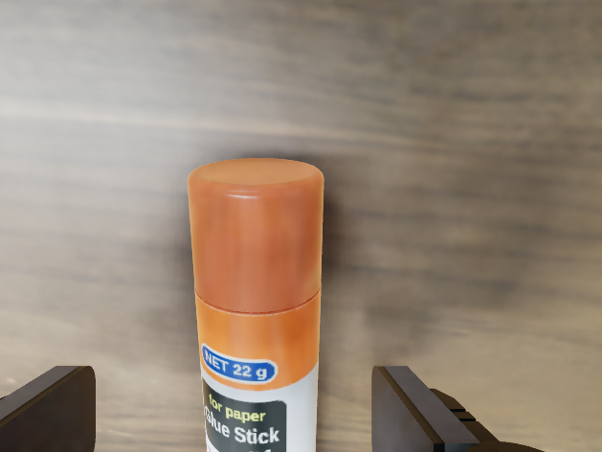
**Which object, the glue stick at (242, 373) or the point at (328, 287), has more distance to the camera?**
The farther one is the point at (328, 287).

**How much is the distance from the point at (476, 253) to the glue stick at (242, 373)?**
approx 2.5 in

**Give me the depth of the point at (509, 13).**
Approximately 3.7 in.

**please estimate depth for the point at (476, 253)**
The camera is 4.4 in from the point at (476, 253).

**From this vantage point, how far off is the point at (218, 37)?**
About 3.6 in from the camera.

